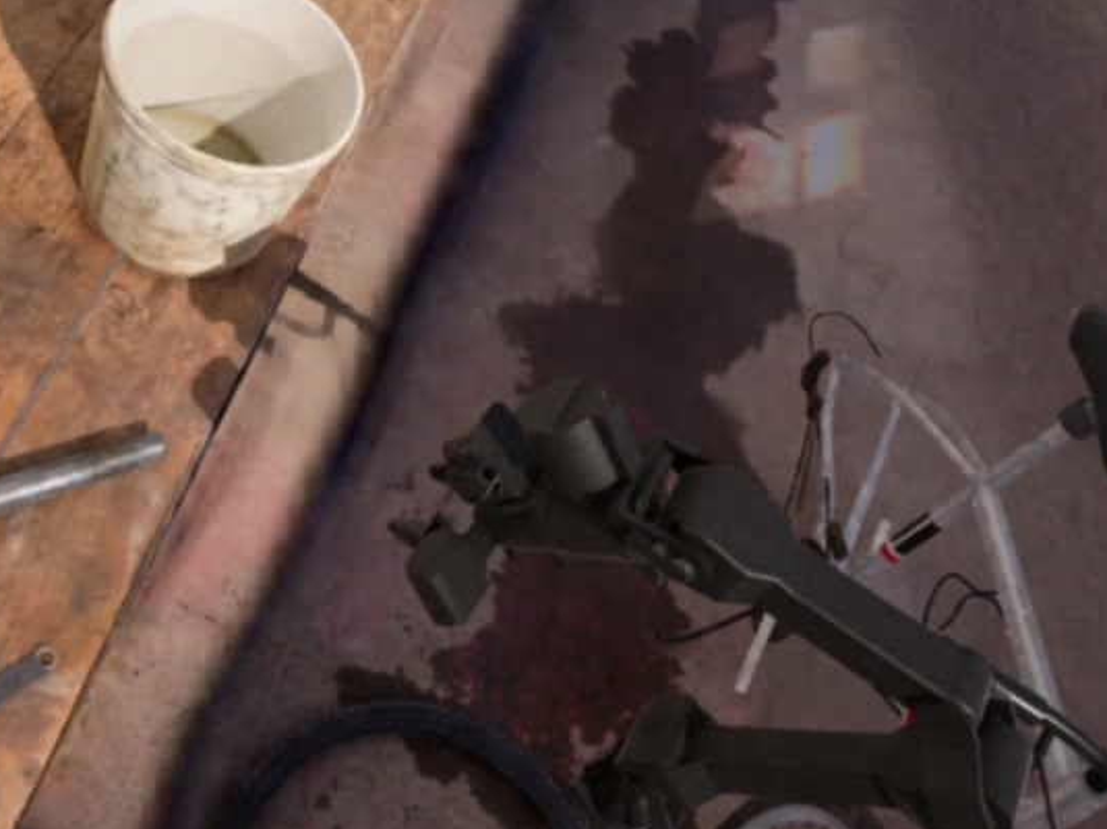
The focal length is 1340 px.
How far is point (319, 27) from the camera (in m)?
1.204
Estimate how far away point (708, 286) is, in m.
2.879
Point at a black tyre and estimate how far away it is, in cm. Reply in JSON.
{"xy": [307, 747], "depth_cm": 200.2}
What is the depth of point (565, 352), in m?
2.634
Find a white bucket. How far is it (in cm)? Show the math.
Location: (185, 129)
Edge pixels: (95, 101), (347, 141)
Span in the image = sqrt((347 - 95)^2 + (141 - 101)^2) = 255 px
Physical span ≈ 21.4 cm
Distance from the camera = focal length * physical span / span in the image = 1340 * 21.4 / 255 = 112.5 cm
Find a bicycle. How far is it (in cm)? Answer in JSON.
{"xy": [983, 486], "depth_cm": 187.6}
